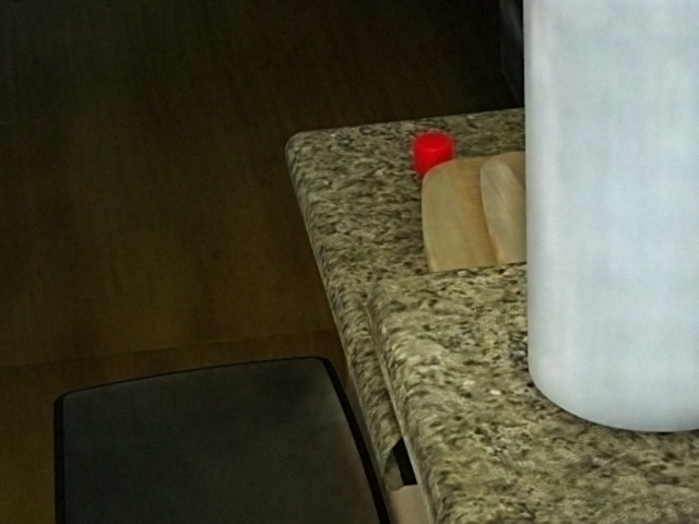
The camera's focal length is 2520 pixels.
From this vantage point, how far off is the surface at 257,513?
6.4 feet

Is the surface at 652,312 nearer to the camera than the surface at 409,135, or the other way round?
The surface at 652,312

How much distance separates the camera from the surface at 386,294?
5.3 feet

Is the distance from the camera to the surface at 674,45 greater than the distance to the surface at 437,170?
No

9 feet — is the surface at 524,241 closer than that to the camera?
Yes

